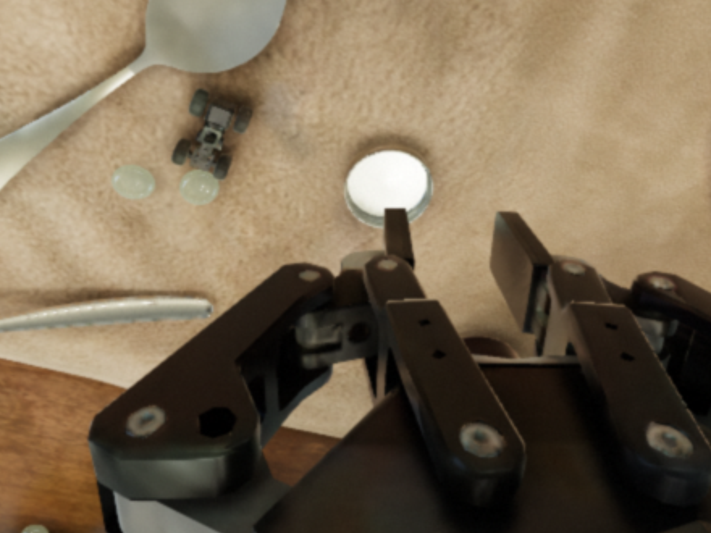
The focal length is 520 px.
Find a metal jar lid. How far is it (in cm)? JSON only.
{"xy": [393, 172], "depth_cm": 25.1}
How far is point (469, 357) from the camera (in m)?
0.085
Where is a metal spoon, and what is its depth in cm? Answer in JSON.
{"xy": [241, 8], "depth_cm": 20.7}
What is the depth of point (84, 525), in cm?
37.4
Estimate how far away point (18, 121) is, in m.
0.228
